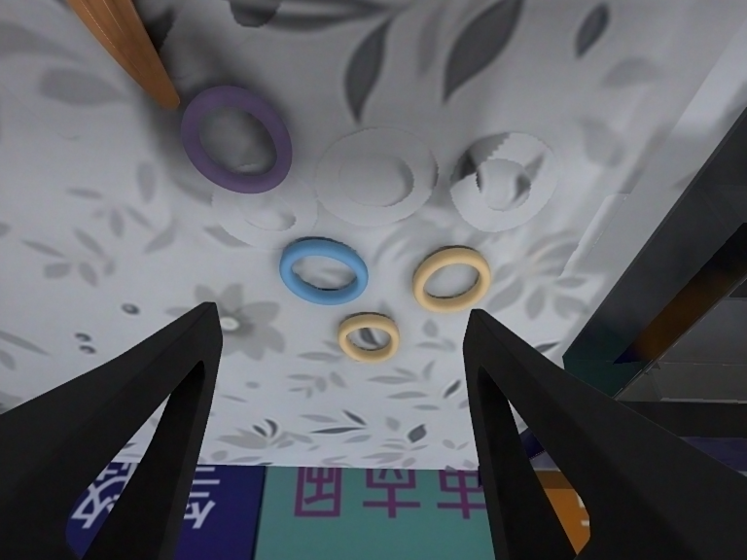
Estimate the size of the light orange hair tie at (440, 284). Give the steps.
True span ≈ 3.7 cm
Opposite edges: (413, 293), (489, 268)
Span in the image = sqrt((489 - 413)^2 + (293 - 268)^2) = 80 px
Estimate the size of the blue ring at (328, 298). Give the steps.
True span ≈ 4.1 cm
Opposite edges: (280, 261), (367, 283)
Span in the image = sqrt((367 - 280)^2 + (283 - 261)^2) = 90 px
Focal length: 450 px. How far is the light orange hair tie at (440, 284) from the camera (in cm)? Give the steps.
Depth = focal length * true span / span in the image = 450 * 3.7 / 80 = 20.8 cm
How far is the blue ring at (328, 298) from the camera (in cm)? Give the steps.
Depth = focal length * true span / span in the image = 450 * 4.1 / 90 = 20.5 cm
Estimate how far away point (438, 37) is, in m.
0.14
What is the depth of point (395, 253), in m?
0.20
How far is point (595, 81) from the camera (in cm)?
14.5
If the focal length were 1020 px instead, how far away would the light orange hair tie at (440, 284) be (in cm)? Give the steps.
Depth = focal length * true span / span in the image = 1020 * 3.7 / 80 = 47.2 cm
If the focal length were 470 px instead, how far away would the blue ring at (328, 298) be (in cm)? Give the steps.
Depth = focal length * true span / span in the image = 470 * 4.1 / 90 = 21.4 cm
